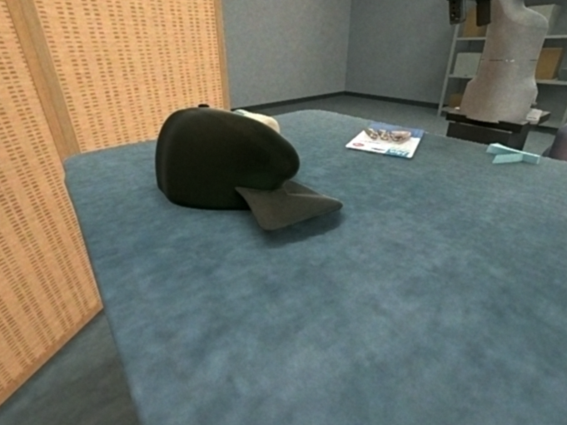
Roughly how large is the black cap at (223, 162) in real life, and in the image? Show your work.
Real span ≈ 22.5 cm
Edges: (156, 144), (310, 187)
Span in pixels = √((310 - 156)² + (187 - 144)²) = 160 px
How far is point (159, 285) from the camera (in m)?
0.260
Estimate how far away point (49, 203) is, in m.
0.834
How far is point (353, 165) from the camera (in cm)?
50.4
